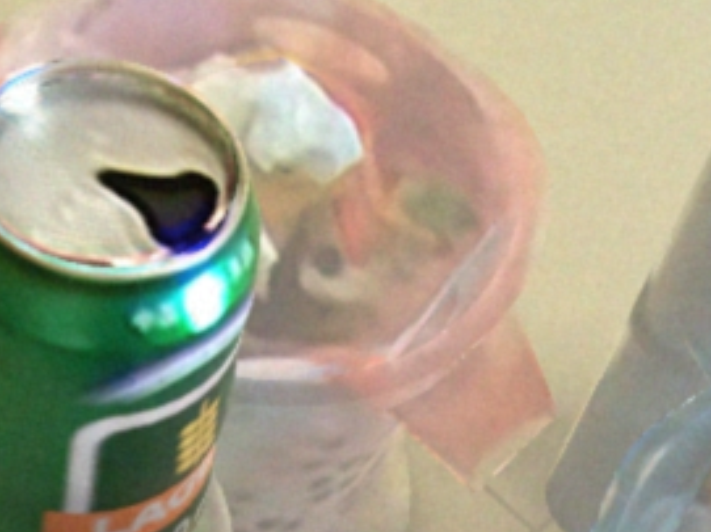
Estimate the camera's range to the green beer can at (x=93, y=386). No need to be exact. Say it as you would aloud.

thirty-six centimetres

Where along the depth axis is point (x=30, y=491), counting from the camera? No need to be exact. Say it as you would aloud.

thirty-nine centimetres

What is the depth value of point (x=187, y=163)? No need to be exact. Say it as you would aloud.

thirty-seven centimetres

